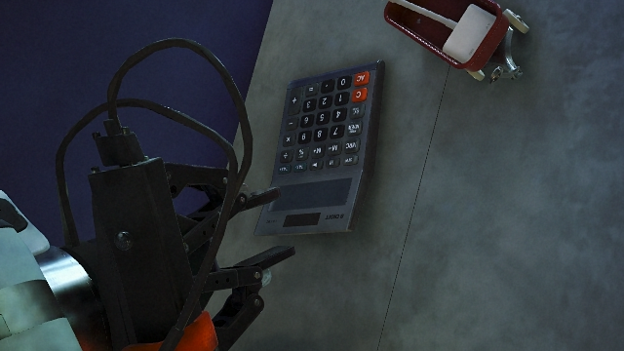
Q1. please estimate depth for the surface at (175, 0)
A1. ~0.756m

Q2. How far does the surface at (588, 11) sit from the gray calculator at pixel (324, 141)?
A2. ~0.222m

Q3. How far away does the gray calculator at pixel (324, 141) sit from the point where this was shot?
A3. ~0.669m

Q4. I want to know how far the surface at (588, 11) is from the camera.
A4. ~0.553m

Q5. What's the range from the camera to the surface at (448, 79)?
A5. ~0.619m

